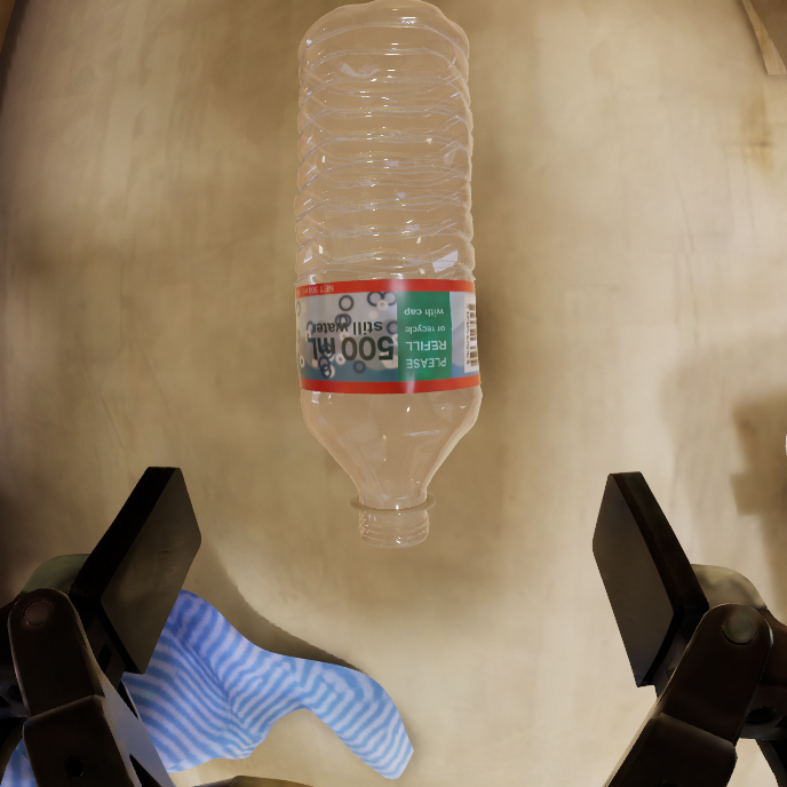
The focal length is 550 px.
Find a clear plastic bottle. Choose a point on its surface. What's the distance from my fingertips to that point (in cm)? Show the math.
Where the fingertips would meet: at (392, 476), depth ~ 11.8 cm
Clear plastic bottle: at (375, 185), depth ~ 16.3 cm
Forward = object depth - fingertip depth = 16.3 - 11.8 = 4.5 cm
Right of the fingertips ~ -0.8 cm
Down from the fingertips ~ -7.8 cm
Total distance = sqrt(forward**2 + right**2 + down**2) = sqrt(4.5**2 + (-0.8)**2 + (-7.8)**2) = 9.0 cm
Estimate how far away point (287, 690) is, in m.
0.223
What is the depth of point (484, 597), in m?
0.218
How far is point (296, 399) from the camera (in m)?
0.236
